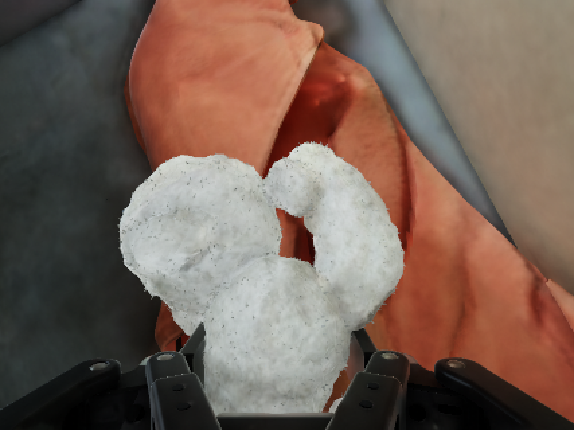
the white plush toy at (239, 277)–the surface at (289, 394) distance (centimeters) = 4.2
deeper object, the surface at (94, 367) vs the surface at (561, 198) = surface at (561, 198)
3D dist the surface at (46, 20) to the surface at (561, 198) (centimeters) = 36.6
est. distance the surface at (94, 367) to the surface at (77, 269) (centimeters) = 19.6
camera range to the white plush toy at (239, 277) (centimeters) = 12.7
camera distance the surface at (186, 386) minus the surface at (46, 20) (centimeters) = -19.7
